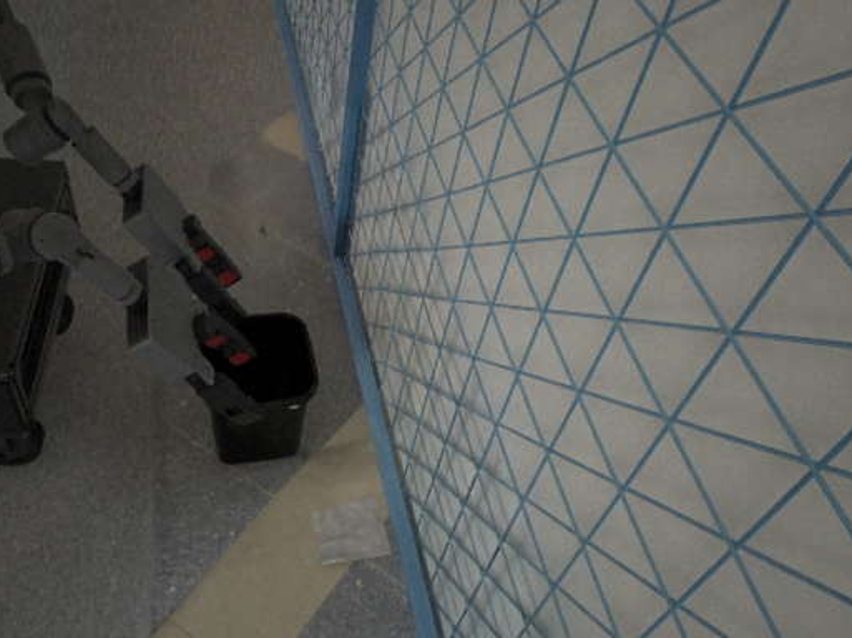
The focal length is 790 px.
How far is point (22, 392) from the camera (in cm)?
129.3
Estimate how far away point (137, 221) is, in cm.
129.2
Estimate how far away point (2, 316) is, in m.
1.269
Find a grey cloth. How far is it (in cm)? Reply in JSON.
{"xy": [347, 537], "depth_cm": 152.9}
